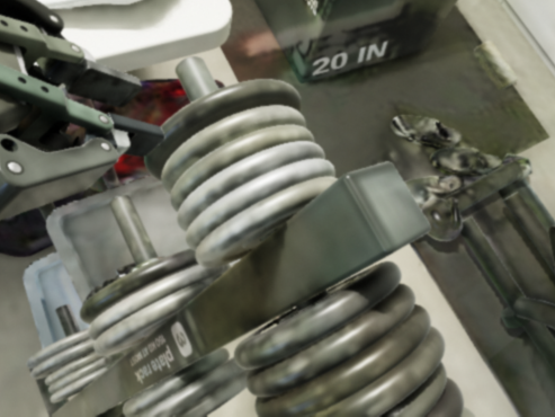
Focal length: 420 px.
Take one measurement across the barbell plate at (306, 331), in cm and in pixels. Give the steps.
True size ~ 12.2 cm
Edges: (236, 363), (400, 271)
Apparent size = sqrt((400 - 236)**2 + (363 - 271)**2) = 188 px
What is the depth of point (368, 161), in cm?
160.4
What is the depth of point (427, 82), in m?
1.842
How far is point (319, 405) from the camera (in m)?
0.237
